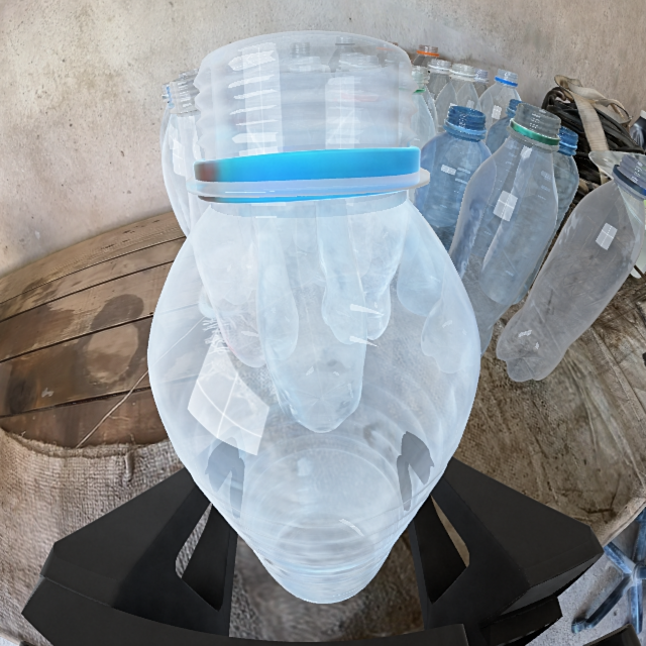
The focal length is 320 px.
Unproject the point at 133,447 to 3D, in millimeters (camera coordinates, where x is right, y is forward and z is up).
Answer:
(-170, 237, -112)

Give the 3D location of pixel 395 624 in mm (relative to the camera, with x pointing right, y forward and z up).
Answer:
(51, 150, -213)

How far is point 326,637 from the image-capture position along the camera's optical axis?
0.146 m

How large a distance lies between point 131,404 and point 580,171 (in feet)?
2.290

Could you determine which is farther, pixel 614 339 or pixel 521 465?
pixel 614 339

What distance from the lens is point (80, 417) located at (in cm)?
25.6

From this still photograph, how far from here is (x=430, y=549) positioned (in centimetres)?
7.6

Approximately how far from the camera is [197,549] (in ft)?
0.249

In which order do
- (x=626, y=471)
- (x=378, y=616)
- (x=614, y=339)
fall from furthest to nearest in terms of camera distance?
1. (x=614, y=339)
2. (x=626, y=471)
3. (x=378, y=616)

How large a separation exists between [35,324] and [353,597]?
1.688 feet

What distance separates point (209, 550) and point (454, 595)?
0.231ft

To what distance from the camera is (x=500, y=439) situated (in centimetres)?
23.4

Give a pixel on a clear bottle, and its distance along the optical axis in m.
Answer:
[312, 405], 0.031 m

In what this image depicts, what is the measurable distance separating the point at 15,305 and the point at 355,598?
62.8 centimetres

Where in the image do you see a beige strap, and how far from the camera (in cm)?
[599, 137], 29.3 cm

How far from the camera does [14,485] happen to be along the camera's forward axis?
196mm

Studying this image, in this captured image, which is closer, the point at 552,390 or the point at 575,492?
the point at 575,492

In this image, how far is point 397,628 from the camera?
147 mm

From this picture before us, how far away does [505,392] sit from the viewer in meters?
0.261
